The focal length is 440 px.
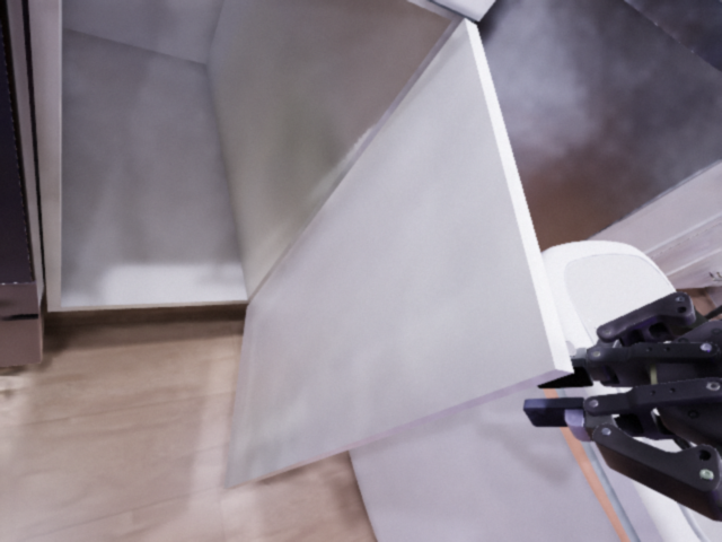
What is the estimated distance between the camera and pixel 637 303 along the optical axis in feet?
1.780

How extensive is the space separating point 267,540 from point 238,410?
0.253 meters

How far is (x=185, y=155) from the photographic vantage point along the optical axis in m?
0.867

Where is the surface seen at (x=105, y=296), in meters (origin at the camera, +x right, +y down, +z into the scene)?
(-0.388, 0.039, 0.668)

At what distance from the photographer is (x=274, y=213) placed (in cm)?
68.5

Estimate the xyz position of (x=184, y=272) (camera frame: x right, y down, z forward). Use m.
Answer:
(-0.301, 0.003, 0.750)

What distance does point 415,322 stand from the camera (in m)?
0.310

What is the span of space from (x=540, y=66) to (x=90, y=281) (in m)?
0.666

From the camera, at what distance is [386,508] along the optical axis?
77.9 cm

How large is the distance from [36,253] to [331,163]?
1.087 ft

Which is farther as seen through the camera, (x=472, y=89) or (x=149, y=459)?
(x=149, y=459)

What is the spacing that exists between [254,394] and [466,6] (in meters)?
0.518

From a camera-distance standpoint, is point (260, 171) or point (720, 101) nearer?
point (720, 101)

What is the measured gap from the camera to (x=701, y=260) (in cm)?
140.5

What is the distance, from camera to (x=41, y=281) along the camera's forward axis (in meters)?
0.522

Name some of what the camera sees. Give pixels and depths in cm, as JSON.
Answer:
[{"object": "cabinet door", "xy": [450, 322], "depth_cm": 27.7}]

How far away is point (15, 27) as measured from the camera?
0.837 feet

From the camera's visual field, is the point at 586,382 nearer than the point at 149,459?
Yes
